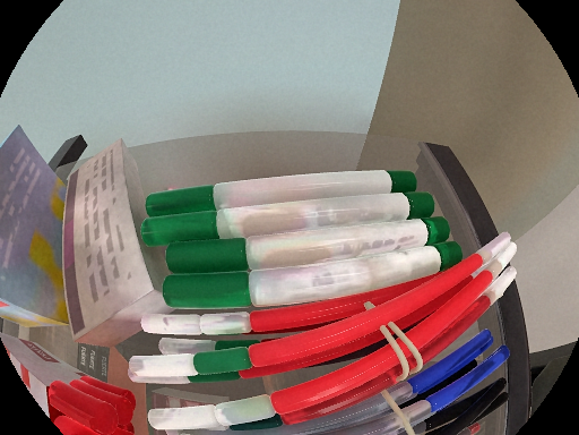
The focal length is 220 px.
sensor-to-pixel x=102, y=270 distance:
7.1 cm.
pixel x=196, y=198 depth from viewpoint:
9.7 cm.
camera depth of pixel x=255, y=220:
8.8 cm.
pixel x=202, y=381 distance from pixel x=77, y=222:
11.2 cm.
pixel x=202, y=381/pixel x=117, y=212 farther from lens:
Pixel x=117, y=212.
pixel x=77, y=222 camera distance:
8.4 cm.
